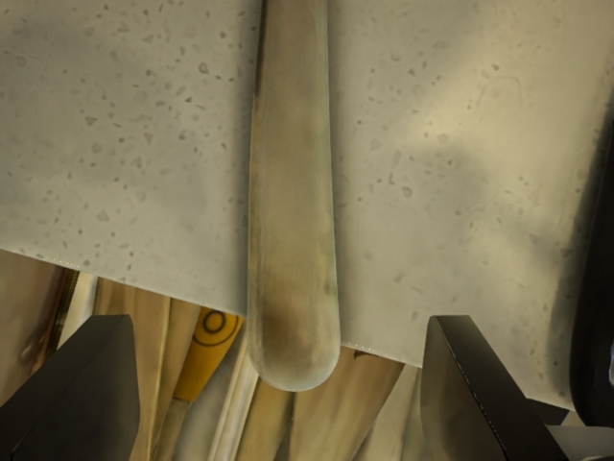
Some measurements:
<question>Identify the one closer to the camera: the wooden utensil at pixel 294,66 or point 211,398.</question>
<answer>The wooden utensil at pixel 294,66.</answer>
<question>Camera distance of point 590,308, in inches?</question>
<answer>Approximately 6.0 inches.</answer>
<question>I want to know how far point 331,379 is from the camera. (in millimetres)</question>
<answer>Approximately 278 millimetres.</answer>
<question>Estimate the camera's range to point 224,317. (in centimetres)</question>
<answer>Approximately 31.4 centimetres.</answer>
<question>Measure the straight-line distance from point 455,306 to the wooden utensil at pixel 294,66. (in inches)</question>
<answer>Approximately 3.5 inches.</answer>
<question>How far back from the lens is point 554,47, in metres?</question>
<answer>Approximately 0.169 metres.</answer>
